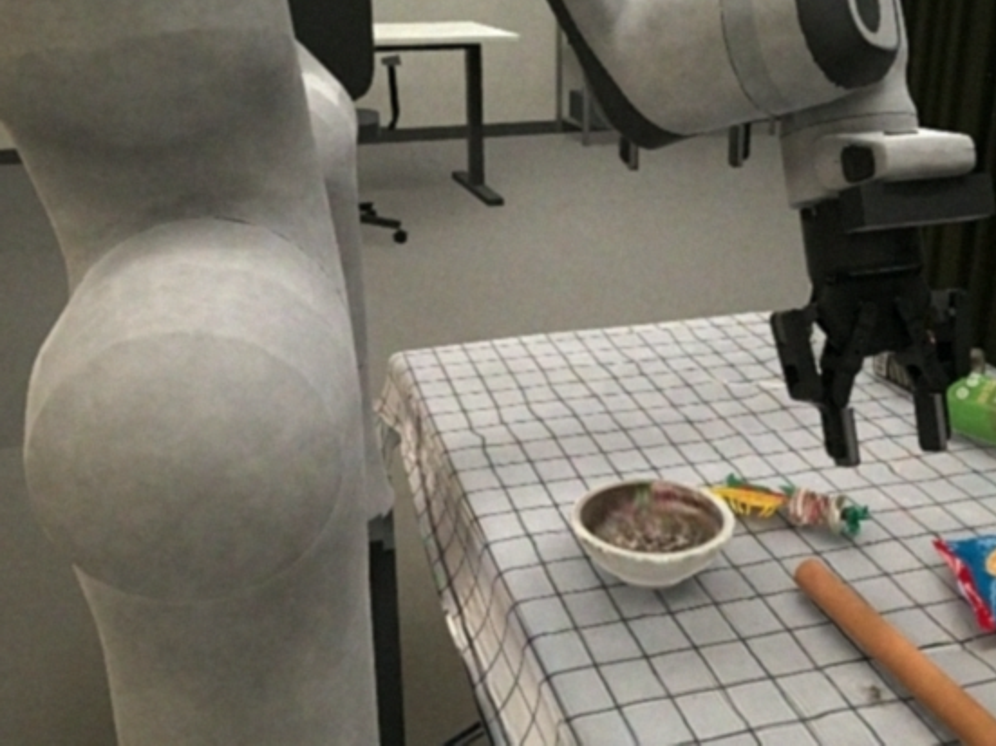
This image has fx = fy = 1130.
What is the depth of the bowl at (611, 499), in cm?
88.8
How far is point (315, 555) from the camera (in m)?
0.395
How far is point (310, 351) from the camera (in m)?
0.361
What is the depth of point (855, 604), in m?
0.844
